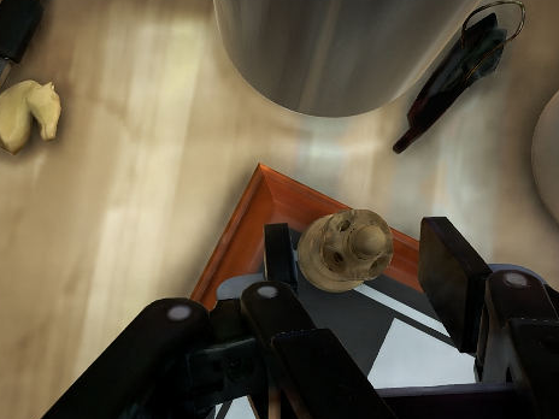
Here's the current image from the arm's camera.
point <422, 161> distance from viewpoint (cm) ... 23.8
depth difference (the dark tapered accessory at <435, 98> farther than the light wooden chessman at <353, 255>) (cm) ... 8.2
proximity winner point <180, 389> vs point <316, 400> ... point <316, 400>
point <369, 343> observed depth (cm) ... 20.6
